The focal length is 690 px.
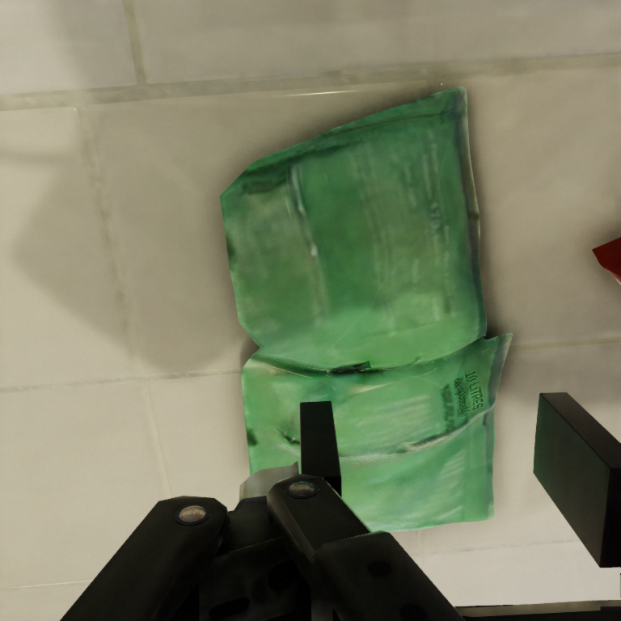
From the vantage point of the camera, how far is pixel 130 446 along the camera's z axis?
0.28 m

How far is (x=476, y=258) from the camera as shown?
23.8 cm

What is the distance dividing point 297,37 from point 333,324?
9.1cm

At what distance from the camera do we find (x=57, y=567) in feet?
1.02

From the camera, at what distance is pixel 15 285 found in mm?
241

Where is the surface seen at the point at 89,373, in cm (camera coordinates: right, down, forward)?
(-8.4, 2.4, 26.1)

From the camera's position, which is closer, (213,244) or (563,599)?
(213,244)

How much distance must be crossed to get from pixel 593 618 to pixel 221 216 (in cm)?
17.2

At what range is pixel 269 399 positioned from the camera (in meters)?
0.25

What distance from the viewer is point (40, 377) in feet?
0.85

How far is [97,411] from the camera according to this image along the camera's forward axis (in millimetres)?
270

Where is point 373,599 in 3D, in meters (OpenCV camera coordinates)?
(0.008, 0.036, 0.085)

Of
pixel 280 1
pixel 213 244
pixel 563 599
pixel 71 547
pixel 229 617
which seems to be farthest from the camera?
pixel 563 599

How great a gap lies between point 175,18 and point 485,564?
0.27 meters

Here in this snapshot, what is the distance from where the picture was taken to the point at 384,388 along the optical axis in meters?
0.25

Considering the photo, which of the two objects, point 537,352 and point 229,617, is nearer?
point 229,617

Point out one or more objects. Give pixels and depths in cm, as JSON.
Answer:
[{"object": "green packet", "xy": [417, 433], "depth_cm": 25.9}]

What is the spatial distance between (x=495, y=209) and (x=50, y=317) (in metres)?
0.16
